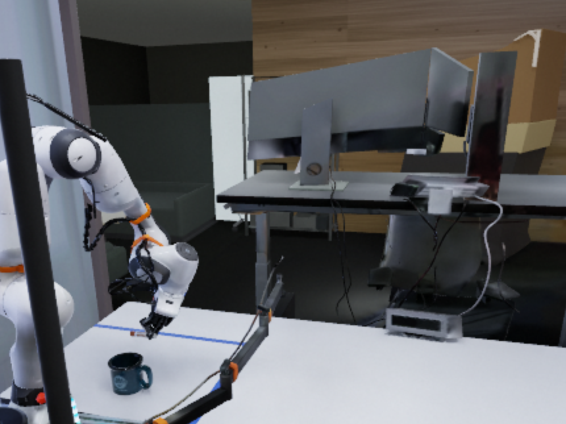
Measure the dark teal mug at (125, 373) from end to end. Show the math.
True span ≈ 12.0 cm
Edge pixels: (110, 376), (151, 369)
Span in the image = √((151 − 110)² + (376 − 369)²) = 42 px
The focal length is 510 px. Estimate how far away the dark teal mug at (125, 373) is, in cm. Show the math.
Depth = focal length × true span / span in the image = 510 × 12.0 / 42 = 145.7 cm
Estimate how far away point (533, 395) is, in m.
1.448
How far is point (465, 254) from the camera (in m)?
2.569
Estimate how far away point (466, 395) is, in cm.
145.6
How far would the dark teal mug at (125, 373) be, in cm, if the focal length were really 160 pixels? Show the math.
Depth = focal length × true span / span in the image = 160 × 12.0 / 42 = 45.7 cm
